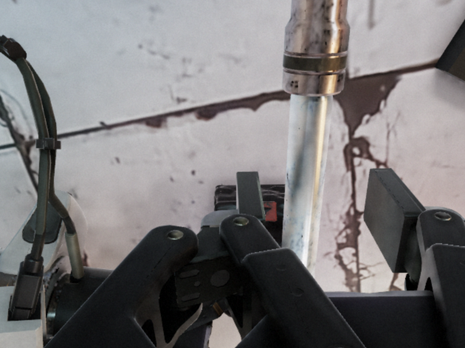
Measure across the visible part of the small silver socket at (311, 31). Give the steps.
Physical span ≈ 2.1 cm
Endpoints: (284, 30), (349, 34)
Span in the image = √((349 − 284)² + (34 − 30)²) = 65 px
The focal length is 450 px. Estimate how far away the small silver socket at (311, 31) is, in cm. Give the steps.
Distance = focal length × physical span / span in the image = 450 × 2.1 / 65 = 14.5 cm
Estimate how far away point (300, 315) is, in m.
0.085
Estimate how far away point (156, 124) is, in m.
0.403
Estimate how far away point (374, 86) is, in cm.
39.0
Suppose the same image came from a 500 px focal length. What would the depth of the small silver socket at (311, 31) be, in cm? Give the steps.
Distance = focal length × physical span / span in the image = 500 × 2.1 / 65 = 16.2 cm
